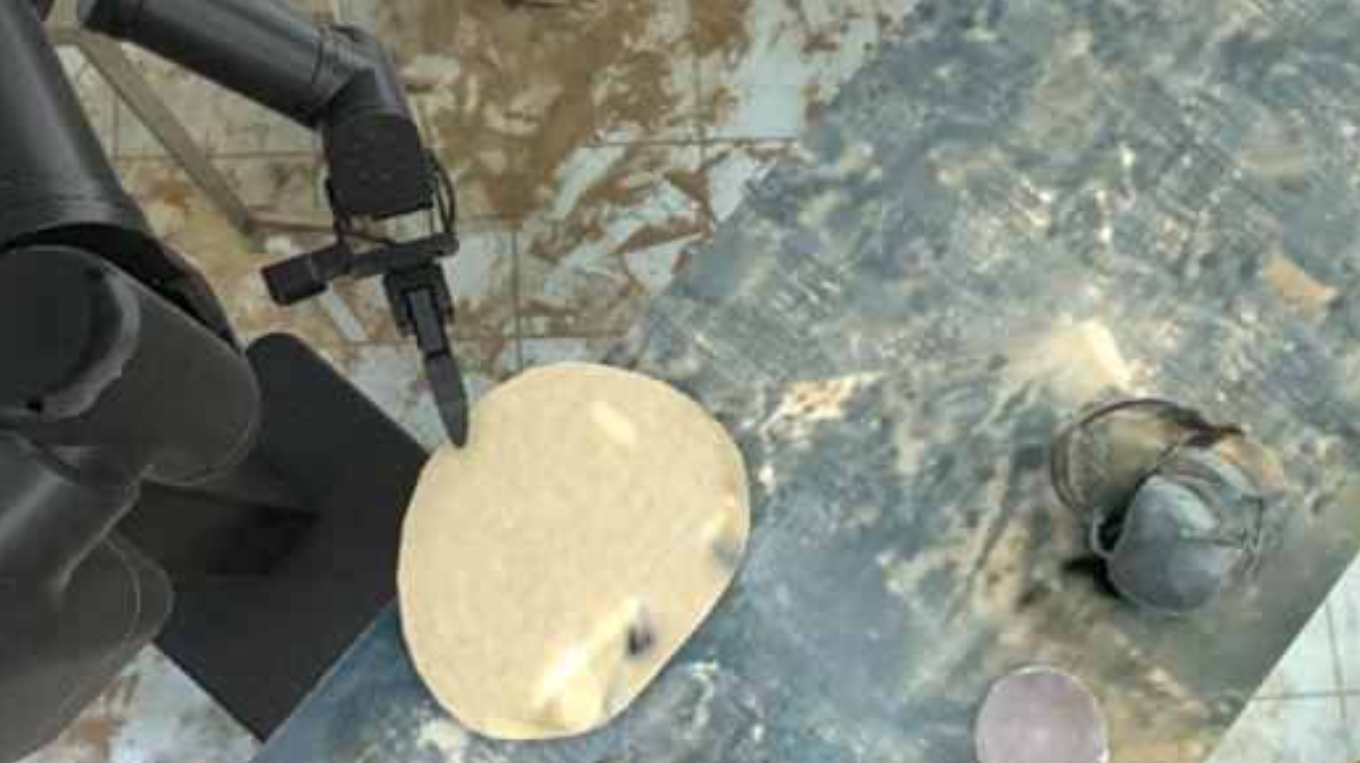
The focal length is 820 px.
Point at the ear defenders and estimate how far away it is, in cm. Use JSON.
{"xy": [1168, 550], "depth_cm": 70.5}
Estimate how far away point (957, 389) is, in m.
0.795
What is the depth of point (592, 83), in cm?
193.1
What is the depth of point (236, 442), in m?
0.447
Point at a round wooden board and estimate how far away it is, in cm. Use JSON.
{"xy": [640, 508], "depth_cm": 74.7}
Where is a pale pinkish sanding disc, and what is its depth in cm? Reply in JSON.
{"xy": [1028, 727], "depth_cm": 75.8}
